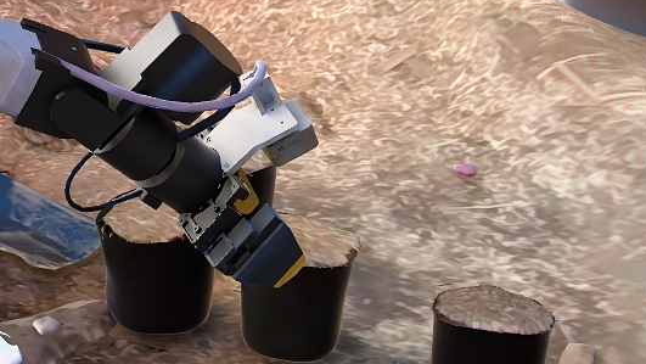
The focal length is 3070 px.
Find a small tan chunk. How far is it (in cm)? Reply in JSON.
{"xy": [580, 360], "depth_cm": 261.5}
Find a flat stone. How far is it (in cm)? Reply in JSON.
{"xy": [89, 328], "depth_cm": 262.6}
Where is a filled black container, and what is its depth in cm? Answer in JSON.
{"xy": [476, 358], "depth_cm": 248.7}
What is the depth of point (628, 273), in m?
2.741
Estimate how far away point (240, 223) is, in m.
2.422
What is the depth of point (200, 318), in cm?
263.5
